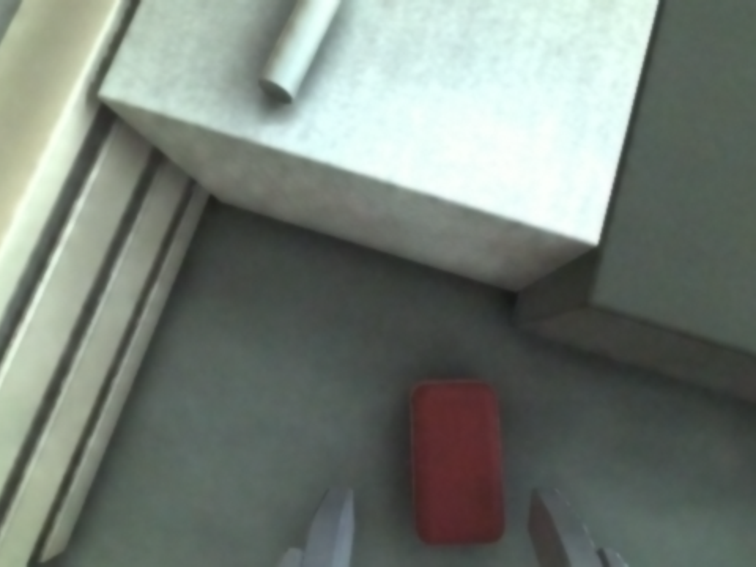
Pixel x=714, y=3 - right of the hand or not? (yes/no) yes
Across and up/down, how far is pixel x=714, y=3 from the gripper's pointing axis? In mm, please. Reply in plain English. The sideways and vertical offset from the gripper's axis to pixel x=714, y=3 is 64 millimeters right and 128 millimeters up.
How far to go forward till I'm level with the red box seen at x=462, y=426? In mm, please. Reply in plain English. To be level with the red box seen at x=462, y=426, the gripper must still advance 11 millimeters.
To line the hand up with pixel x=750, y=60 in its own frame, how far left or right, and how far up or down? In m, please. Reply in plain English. To center pixel x=750, y=60 on the tool axis, the gripper moves 0.071 meters right and 0.114 meters up.
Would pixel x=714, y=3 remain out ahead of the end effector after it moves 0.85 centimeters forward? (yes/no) yes
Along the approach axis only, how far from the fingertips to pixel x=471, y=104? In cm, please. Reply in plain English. The gripper's remaining advance to be level with pixel x=471, y=104 is 0.8 centimeters.
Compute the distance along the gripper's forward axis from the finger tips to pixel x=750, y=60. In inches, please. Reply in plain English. The fingertips would draw even with pixel x=750, y=60 after a forward move of 0.5 inches.
